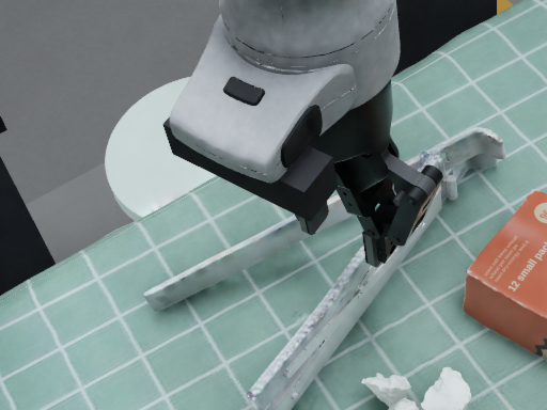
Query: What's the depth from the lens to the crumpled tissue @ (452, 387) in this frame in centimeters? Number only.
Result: 76.4
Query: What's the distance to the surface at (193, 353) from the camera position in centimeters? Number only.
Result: 84.2
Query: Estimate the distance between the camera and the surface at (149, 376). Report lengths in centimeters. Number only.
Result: 83.6
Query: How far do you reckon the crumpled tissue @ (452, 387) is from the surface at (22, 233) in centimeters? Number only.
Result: 47.1
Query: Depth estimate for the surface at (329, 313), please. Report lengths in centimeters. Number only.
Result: 78.9
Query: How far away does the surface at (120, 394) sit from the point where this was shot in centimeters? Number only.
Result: 83.0
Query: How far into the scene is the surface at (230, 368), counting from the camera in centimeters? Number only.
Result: 83.1
